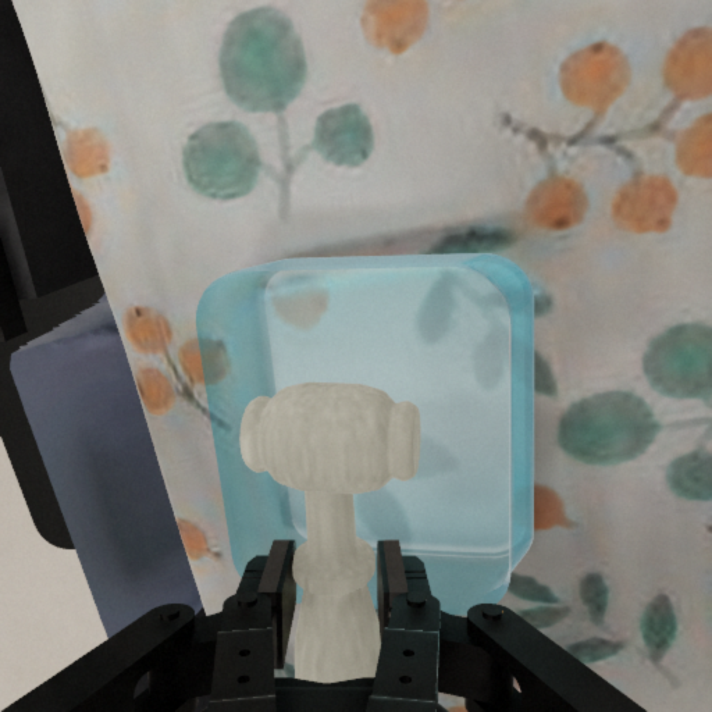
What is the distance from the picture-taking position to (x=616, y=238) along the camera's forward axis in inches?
9.51

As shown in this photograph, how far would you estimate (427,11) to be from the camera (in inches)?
9.06

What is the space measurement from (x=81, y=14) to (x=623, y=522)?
291mm

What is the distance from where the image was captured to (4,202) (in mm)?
290

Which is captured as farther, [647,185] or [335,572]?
[647,185]

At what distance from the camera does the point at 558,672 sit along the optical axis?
0.142 meters

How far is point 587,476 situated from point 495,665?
0.429 ft

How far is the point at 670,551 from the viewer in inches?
10.89

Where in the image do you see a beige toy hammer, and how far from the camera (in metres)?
[313, 426], 0.181 metres

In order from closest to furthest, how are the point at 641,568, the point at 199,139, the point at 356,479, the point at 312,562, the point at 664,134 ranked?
the point at 356,479 → the point at 312,562 → the point at 664,134 → the point at 199,139 → the point at 641,568

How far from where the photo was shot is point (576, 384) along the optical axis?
26.2 centimetres

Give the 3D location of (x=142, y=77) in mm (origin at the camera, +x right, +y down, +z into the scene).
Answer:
(-82, -106, 258)

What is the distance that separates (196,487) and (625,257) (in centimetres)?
20.9

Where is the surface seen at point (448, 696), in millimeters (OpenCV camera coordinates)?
(45, 164, 325)

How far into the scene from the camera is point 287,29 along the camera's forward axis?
0.241 metres

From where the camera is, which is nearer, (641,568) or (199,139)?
(199,139)

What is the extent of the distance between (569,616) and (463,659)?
156 mm

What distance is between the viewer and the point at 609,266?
0.245m
